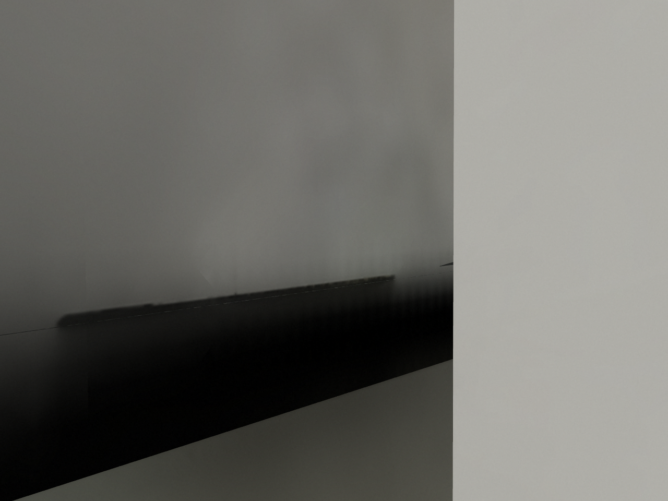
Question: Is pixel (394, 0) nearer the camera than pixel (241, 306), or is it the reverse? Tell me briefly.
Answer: Pixel (241, 306) is nearer the lens.

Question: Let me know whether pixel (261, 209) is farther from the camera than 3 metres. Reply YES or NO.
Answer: NO

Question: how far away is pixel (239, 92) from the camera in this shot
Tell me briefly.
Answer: Somewhere near 1.16 metres.

